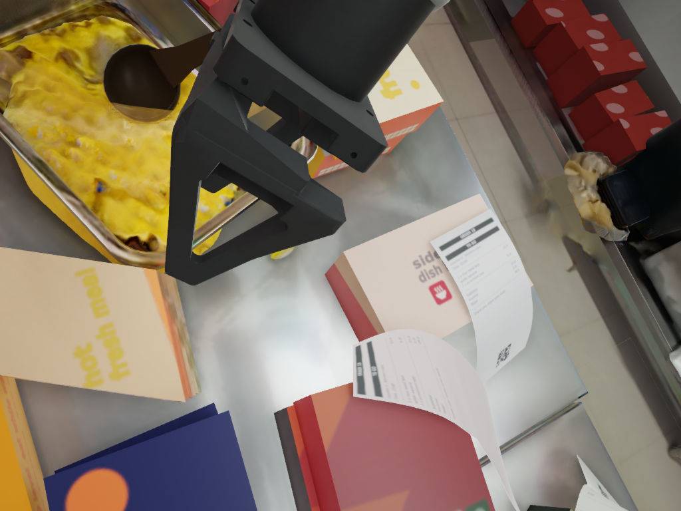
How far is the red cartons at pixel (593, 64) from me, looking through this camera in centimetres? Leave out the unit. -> 148.6
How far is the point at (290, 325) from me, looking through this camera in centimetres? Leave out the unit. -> 46.8
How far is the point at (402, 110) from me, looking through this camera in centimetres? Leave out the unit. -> 46.1
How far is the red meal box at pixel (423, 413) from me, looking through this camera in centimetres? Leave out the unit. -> 35.4
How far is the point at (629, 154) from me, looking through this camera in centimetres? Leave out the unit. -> 147.0
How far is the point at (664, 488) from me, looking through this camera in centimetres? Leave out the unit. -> 148.9
